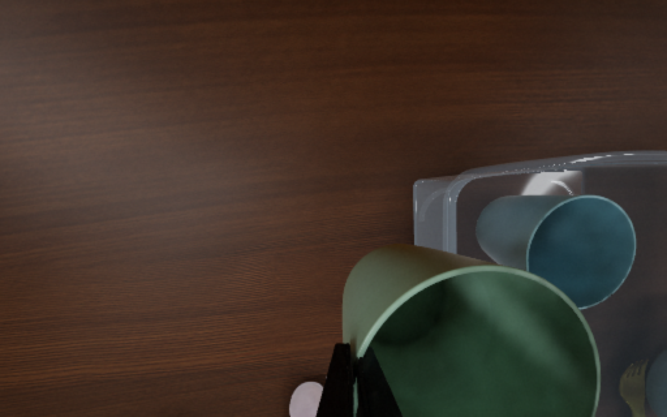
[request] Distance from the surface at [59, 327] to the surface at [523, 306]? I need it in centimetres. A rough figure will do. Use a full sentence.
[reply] distance from the surface at [523, 306] to the surface at [59, 327] is roughly 34cm
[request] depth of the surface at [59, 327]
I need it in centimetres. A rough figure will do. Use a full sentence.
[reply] Along the camera's viewing axis, the surface at [59, 327] is 28cm out.
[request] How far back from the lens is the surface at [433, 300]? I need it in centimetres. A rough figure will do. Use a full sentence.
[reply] Seen from the camera, the surface at [433, 300] lies at a depth of 18cm.
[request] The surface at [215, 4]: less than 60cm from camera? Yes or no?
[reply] Yes
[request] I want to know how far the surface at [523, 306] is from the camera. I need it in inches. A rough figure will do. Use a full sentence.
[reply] The distance between the lens and the surface at [523, 306] is 5in.
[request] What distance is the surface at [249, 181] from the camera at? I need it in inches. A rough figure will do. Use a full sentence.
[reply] Measured from the camera, the surface at [249, 181] is 11in away.
